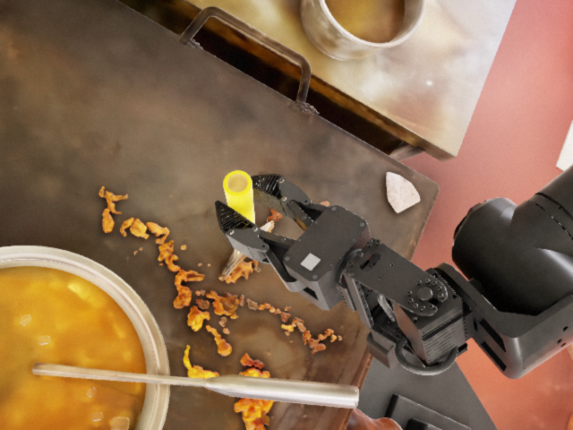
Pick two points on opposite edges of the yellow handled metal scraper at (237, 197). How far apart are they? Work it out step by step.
Actual size ≈ 2.7 cm
Edge pixels: (226, 198), (253, 196)
Size in the image = √((253 − 226)² + (198 − 196)²) = 27 px
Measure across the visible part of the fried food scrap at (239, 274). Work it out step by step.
Actual size ≈ 3.7 cm
Edge pixels: (232, 282), (252, 261)
Size in the image = √((252 − 232)² + (282 − 261)²) = 29 px
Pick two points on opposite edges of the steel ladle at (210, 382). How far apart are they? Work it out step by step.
Actual size ≈ 33.4 cm
Edge pixels: (33, 366), (357, 397)
Size in the image = √((357 − 33)² + (397 − 366)²) = 325 px
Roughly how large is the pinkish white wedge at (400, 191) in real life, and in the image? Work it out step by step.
Actual size ≈ 5.7 cm
Edge pixels: (389, 172), (409, 207)
Size in the image = √((409 − 389)² + (207 − 172)²) = 40 px
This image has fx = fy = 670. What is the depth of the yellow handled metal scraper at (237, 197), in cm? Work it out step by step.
Depth = focal length × actual size ÷ size in the image = 670 × 2.7 ÷ 27 = 67.0 cm
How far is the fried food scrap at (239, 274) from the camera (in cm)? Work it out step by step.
Depth = focal length × actual size ÷ size in the image = 670 × 3.7 ÷ 29 = 85.5 cm
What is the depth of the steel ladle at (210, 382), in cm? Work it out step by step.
Depth = focal length × actual size ÷ size in the image = 670 × 33.4 ÷ 325 = 68.9 cm
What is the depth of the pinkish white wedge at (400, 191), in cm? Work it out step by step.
Depth = focal length × actual size ÷ size in the image = 670 × 5.7 ÷ 40 = 95.5 cm
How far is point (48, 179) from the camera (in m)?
0.79
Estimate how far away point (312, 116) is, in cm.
91.2
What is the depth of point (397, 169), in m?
0.95
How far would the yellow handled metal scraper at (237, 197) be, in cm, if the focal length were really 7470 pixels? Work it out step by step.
Depth = focal length × actual size ÷ size in the image = 7470 × 2.7 ÷ 27 = 747.0 cm
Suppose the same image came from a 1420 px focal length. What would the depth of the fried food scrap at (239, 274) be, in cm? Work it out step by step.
Depth = focal length × actual size ÷ size in the image = 1420 × 3.7 ÷ 29 = 181.2 cm
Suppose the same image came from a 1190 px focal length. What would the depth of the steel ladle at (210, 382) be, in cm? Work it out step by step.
Depth = focal length × actual size ÷ size in the image = 1190 × 33.4 ÷ 325 = 122.3 cm
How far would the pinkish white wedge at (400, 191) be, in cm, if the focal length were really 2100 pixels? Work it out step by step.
Depth = focal length × actual size ÷ size in the image = 2100 × 5.7 ÷ 40 = 299.2 cm
